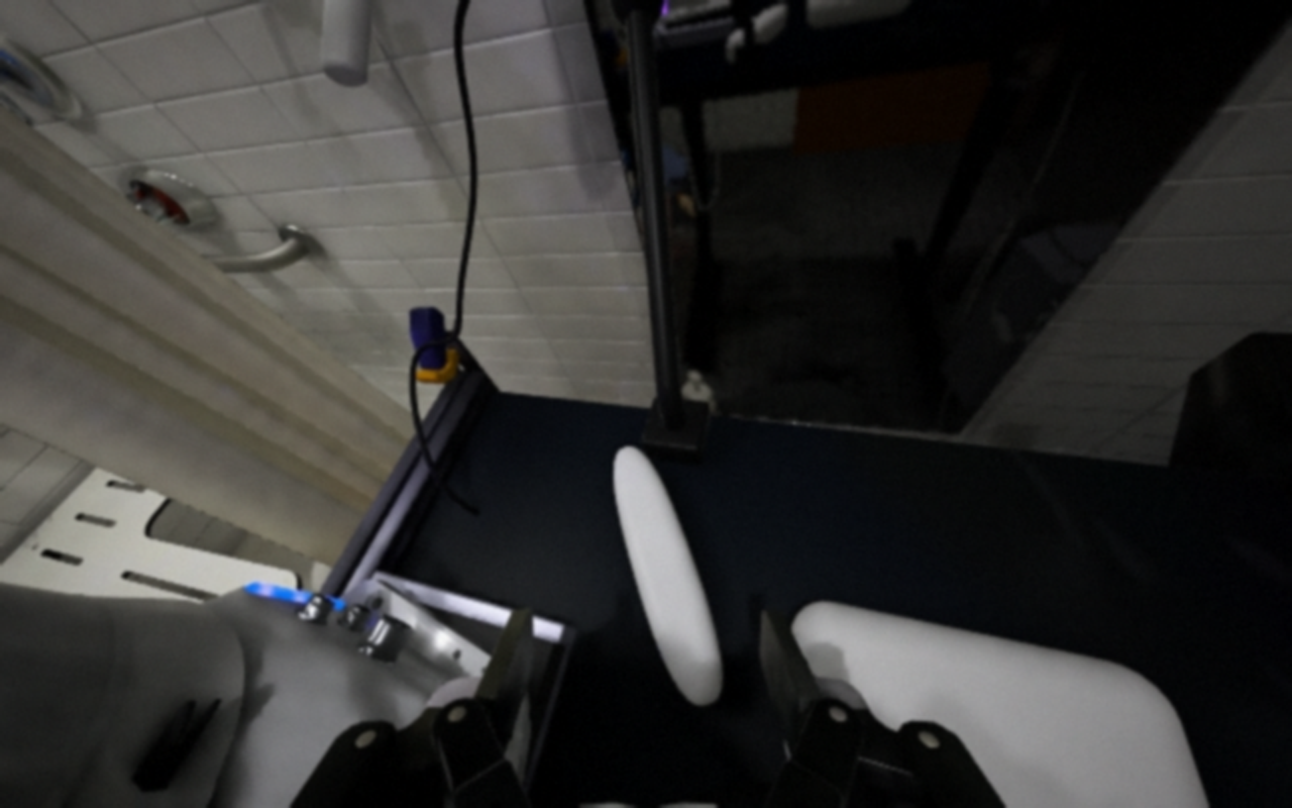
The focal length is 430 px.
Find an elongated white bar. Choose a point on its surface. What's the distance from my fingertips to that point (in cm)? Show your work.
Where the fingertips would meet: at (646, 613), depth ~ 16.3 cm
Elongated white bar: at (679, 582), depth ~ 27.8 cm
Forward = object depth - fingertip depth = 27.8 - 16.3 = 11.5 cm
Right of the fingertips ~ 2.2 cm
Down from the fingertips ~ 3.7 cm
Straight-line distance = sqrt(forward**2 + right**2 + down**2) = sqrt(11.5**2 + 2.2**2 + 3.7**2) = 12.3 cm
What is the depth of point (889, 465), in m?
0.330
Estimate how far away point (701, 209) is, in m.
0.610
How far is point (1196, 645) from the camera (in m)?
0.241
